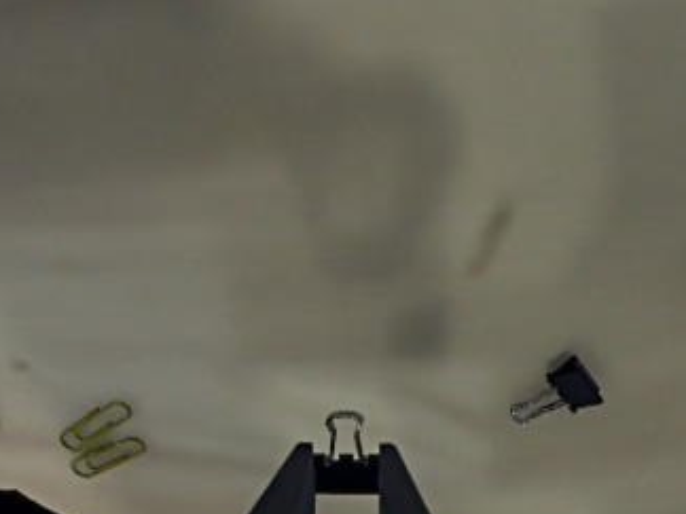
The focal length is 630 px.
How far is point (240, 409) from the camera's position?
0.540 ft

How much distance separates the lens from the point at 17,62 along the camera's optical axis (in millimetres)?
121

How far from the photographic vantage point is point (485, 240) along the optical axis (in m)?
0.137

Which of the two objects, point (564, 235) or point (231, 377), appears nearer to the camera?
point (564, 235)

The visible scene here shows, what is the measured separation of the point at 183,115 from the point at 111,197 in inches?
1.08

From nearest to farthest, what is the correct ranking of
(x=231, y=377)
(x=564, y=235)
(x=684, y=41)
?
(x=684, y=41), (x=564, y=235), (x=231, y=377)

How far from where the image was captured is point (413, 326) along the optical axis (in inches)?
5.86

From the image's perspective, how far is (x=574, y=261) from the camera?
0.455 ft

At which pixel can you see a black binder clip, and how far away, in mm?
(341, 470), 125 mm

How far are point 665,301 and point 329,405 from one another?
9.1 centimetres

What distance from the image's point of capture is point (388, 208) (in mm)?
134

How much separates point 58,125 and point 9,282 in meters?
0.048

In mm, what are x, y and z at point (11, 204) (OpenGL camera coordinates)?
(-81, 11, -138)

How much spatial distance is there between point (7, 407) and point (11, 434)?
0.013 m

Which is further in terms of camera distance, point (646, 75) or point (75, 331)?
point (75, 331)

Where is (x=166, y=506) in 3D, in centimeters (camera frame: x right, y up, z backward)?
(-5.8, -8.2, -18.8)

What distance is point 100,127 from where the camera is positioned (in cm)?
12.8

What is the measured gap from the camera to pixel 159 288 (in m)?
0.147
